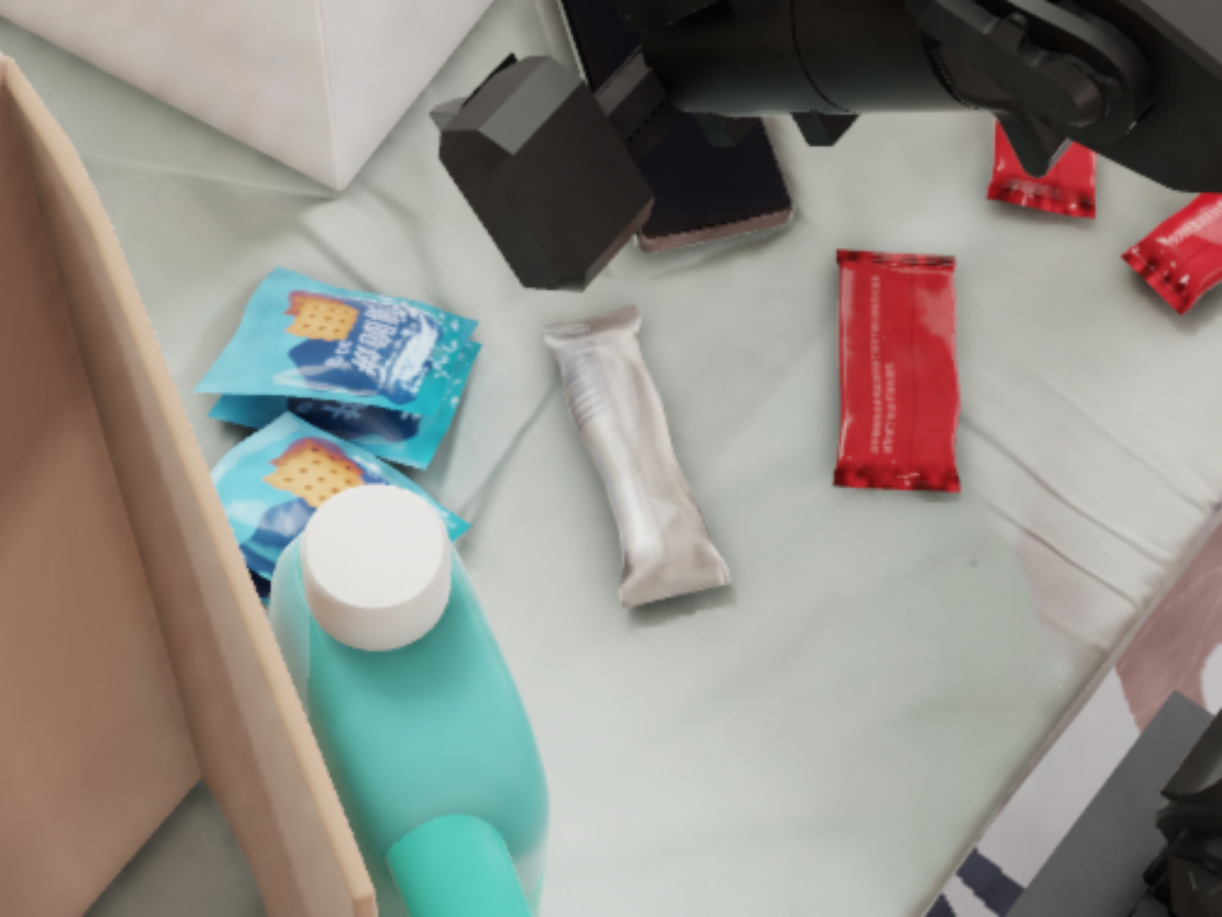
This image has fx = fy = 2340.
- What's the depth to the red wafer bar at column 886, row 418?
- around 1009 millimeters
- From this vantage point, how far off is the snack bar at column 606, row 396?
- around 1009 millimeters
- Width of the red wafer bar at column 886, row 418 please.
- around 51 millimeters
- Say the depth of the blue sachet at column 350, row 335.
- around 1007 millimeters
